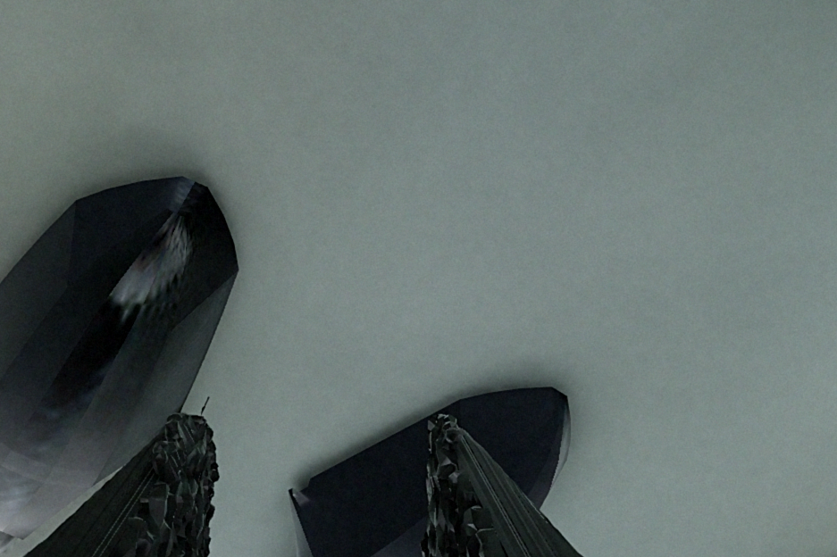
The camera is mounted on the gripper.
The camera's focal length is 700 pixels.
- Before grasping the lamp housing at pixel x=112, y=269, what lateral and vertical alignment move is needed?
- Left 0.033 metres / up 0.016 metres.
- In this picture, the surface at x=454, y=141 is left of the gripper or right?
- Right.
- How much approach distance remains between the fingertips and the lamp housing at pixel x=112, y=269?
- About 0.021 metres.
